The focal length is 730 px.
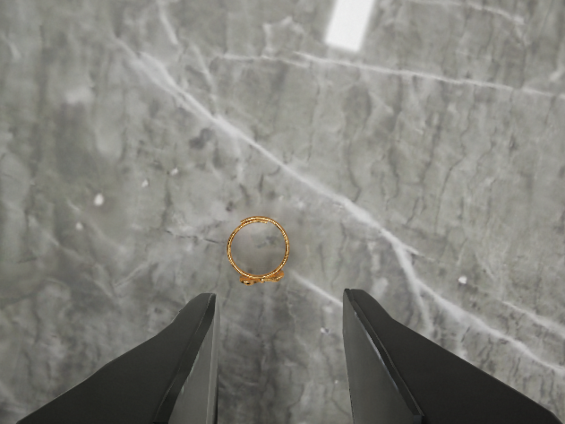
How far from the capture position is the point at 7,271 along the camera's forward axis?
24.4 centimetres

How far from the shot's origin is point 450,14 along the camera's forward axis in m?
0.231

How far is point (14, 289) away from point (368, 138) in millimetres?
129

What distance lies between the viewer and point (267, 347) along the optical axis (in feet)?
0.845

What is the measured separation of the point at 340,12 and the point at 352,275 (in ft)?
0.286

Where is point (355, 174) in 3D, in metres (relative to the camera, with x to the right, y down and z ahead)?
(0.024, -0.012, 0.243)

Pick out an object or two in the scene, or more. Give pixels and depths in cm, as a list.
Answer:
- gold ring (251, 279): 24.5 cm

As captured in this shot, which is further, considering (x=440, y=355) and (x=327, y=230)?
(x=327, y=230)

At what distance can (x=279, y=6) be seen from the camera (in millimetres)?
227

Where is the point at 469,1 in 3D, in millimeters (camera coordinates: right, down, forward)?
(59, -66, 231)

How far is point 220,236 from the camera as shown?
24.6 cm

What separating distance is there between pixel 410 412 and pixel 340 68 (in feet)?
0.463

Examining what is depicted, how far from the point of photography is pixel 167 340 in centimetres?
14.6

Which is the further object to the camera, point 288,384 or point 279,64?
point 288,384

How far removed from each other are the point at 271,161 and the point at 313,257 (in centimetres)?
3.6

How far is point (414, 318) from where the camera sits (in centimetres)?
25.8

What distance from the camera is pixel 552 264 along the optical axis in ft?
0.840
